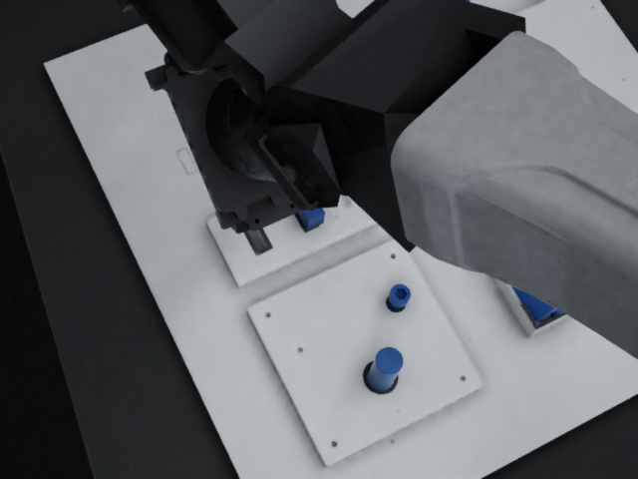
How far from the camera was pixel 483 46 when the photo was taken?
0.315m

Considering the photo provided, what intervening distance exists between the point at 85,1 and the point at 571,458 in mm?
463

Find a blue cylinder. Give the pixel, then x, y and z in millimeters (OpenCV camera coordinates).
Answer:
(381, 373), at (36, 78, 561)

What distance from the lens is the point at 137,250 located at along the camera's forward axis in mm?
628

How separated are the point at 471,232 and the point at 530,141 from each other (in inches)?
1.38

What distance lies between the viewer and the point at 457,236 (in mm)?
304

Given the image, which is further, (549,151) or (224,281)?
(224,281)

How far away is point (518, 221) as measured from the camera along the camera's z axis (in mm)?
278

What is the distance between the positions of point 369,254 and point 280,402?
11.1cm

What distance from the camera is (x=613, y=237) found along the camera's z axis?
0.259m

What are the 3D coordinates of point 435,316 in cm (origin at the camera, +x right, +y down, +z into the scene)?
(7.4, 4.9, 61.4)

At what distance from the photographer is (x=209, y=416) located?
0.598 metres

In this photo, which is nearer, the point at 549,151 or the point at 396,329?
the point at 549,151

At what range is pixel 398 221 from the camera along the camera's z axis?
0.322m

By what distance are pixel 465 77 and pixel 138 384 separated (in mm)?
369

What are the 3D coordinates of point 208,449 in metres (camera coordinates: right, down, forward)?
(-0.067, 0.128, 0.590)

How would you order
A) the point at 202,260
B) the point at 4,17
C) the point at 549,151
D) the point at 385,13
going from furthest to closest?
the point at 4,17, the point at 202,260, the point at 385,13, the point at 549,151

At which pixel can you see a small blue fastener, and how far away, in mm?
(400, 290), 604 mm

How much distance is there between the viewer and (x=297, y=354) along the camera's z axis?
599mm
